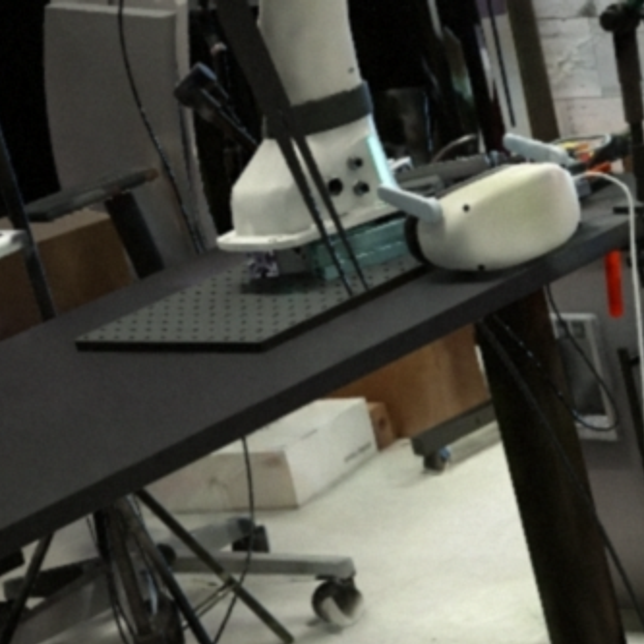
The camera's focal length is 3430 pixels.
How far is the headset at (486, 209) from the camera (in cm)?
382.0
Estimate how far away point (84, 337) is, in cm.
382.7
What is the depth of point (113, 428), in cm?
347.2
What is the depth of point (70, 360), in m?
3.792
